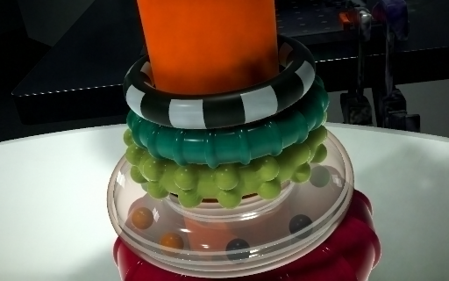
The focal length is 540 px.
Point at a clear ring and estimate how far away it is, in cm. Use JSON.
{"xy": [167, 234], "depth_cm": 15.2}
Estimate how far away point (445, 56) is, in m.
0.567
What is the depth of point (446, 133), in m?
1.884
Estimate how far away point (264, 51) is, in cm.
15.2
